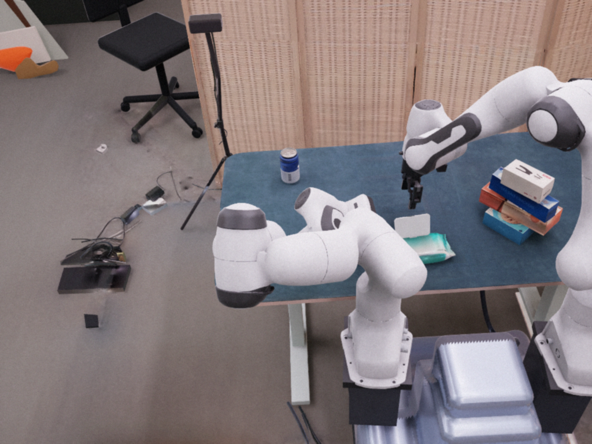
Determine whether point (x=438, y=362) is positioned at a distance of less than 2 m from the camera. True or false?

True

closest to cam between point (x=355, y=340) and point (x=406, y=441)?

point (x=355, y=340)

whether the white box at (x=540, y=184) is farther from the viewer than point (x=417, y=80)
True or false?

False

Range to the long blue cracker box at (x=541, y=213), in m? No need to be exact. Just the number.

1.8

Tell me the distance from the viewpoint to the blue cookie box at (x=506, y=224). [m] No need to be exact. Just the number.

1.8

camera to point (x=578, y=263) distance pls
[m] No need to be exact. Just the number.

1.3

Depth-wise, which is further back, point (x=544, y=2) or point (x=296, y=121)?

point (x=296, y=121)

